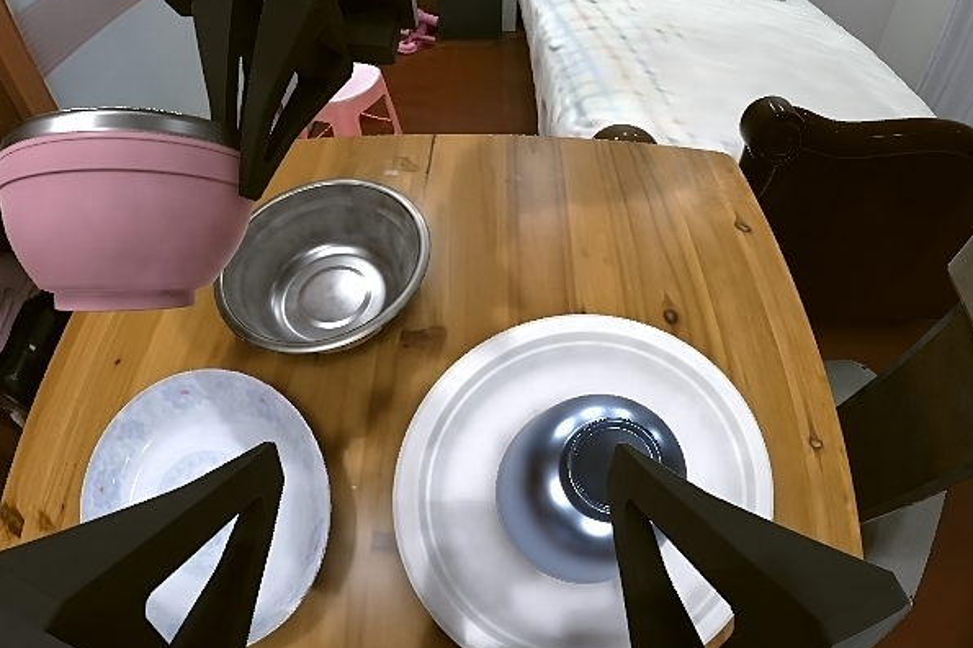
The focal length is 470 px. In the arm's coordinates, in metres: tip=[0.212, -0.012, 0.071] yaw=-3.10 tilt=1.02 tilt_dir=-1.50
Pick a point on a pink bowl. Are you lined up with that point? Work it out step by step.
Pink bowl: at (151, 218)
Spot straight below the gripper: (459, 536)
Error right in the image ≈ -0.098 m
Error up in the image ≈ 0.064 m
Image right, in the arm's axes = (cos(yaw), sin(yaw)) = (cos(-3.10), sin(-3.10)) = (-0.999, -0.042)
Image up, in the arm's axes = (-sin(yaw), cos(yaw)) = (0.042, -0.999)
Move = error right × image right + error up × image up = -0.098 × (-0.999, -0.042) + 0.064 × (0.042, -0.999) = (0.101, -0.060) m
New position = tip + move = (0.212, -0.012) + (0.101, -0.060) = (0.313, -0.072) m
Length of the move = √(0.101² + (-0.060)²) = 0.117 m
Lined up (within 0.02 m)? 0.117 ≥ 0.02, so no
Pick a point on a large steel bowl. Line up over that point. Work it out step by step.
Large steel bowl: at (314, 290)
Spot straight below the gripper: (459, 536)
Error right in the image ≈ -0.115 m
Error up in the image ≈ 0.173 m
Image right, in the arm's axes = (cos(yaw), sin(yaw)) = (cos(-3.10), sin(-3.10)) = (-0.999, -0.042)
Image up, in the arm's axes = (-sin(yaw), cos(yaw)) = (0.042, -0.999)
Move = error right × image right + error up × image up = -0.115 × (-0.999, -0.042) + 0.173 × (0.042, -0.999) = (0.122, -0.168) m
New position = tip + move = (0.212, -0.012) + (0.122, -0.168) = (0.334, -0.180) m
Length of the move = √(0.122² + (-0.168)²) = 0.208 m
Already lined up (within 0.02 m)? 0.208 ≥ 0.02, so no
